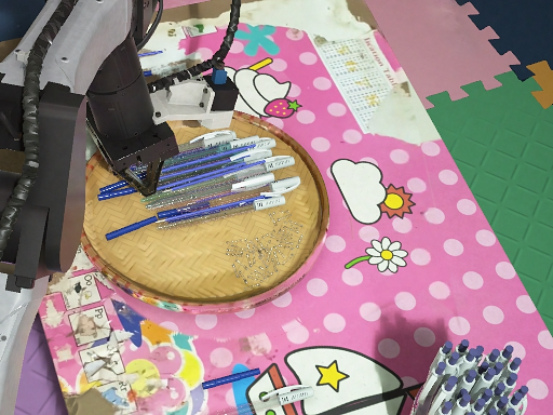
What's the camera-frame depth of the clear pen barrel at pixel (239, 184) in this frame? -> ~1039mm.
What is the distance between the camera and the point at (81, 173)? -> ~665mm.
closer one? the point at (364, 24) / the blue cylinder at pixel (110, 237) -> The blue cylinder at pixel (110, 237).
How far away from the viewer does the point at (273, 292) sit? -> ~966mm.
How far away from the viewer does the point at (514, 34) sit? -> ~1687mm.
